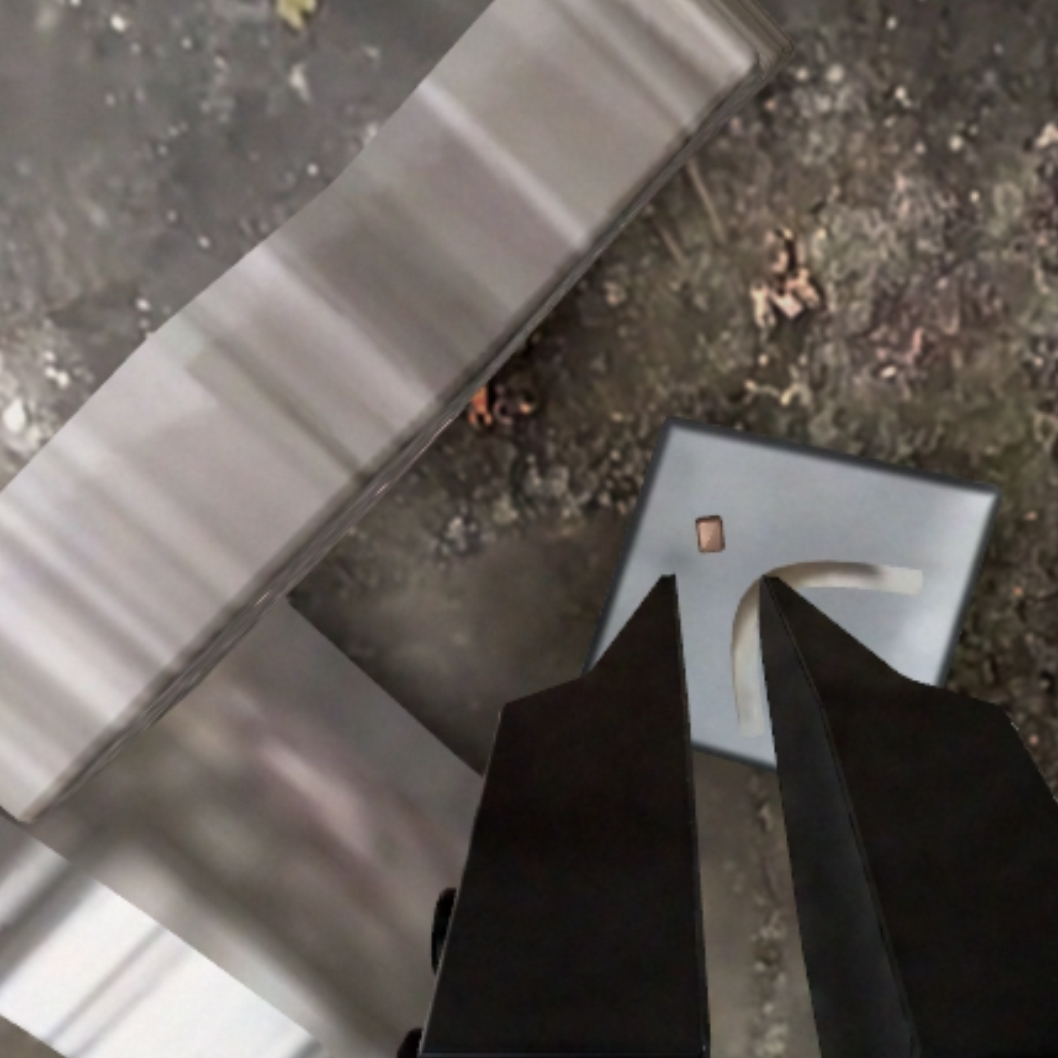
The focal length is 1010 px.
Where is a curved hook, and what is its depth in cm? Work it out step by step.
Pixel: (750, 706)
Opposite edges: (745, 592), (748, 736)
Span in pixels = √((748 - 745)² + (736 - 592)²) = 144 px
Actual span ≈ 1.7 cm
Distance from the camera = focal length · actual span / span in pixels = 1010 · 1.7 / 144 = 11.9 cm
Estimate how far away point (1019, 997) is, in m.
0.045
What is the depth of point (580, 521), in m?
0.119
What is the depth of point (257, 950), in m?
0.080
